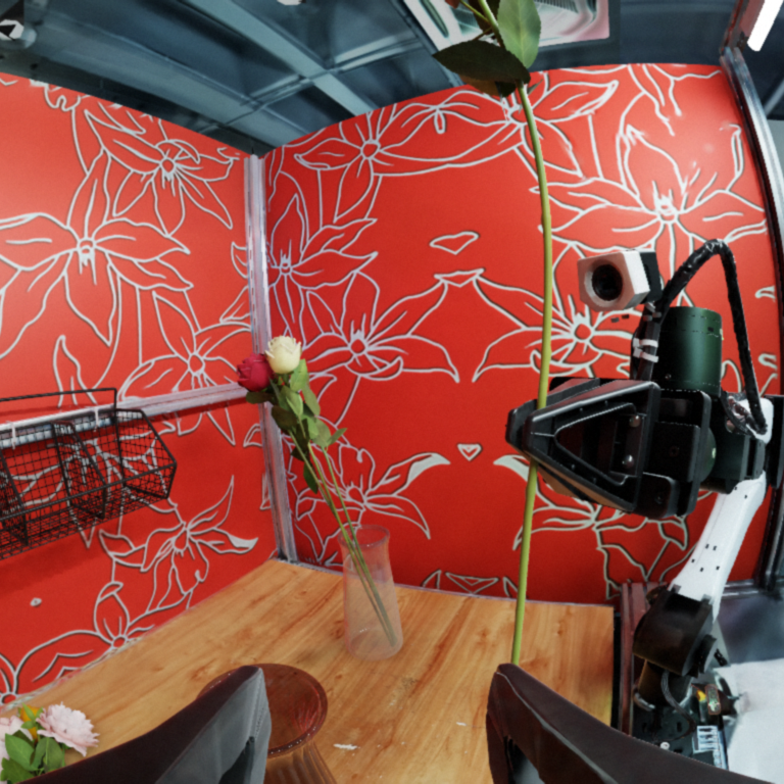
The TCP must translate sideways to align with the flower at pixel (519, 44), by 7.6 cm right.
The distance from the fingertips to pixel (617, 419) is 17.9 cm.
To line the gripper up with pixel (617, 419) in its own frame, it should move 12.2 cm right and 2.9 cm up.
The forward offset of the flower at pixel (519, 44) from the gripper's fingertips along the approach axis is 12.4 cm.
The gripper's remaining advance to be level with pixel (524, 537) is 11.3 cm.
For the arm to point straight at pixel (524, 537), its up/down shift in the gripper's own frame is 2.3 cm down.
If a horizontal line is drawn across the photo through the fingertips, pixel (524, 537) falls above it.
